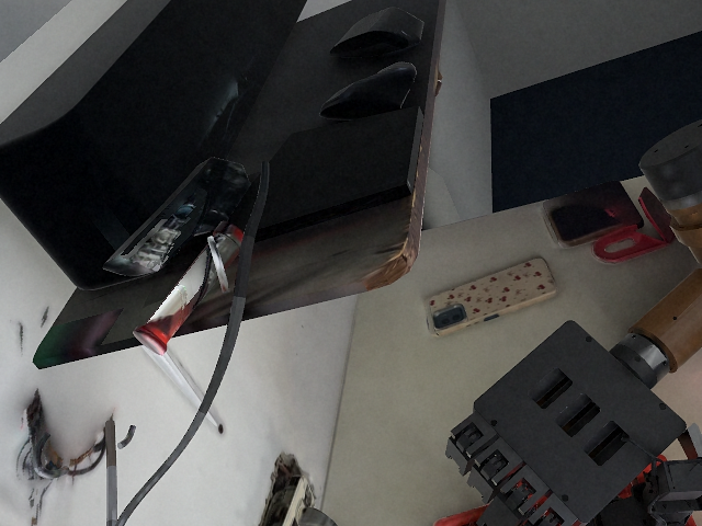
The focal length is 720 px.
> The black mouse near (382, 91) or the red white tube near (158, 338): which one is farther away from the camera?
The black mouse
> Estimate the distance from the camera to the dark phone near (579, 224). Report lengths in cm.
102.3 cm
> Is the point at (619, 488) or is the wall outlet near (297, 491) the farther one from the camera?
The wall outlet near (297, 491)
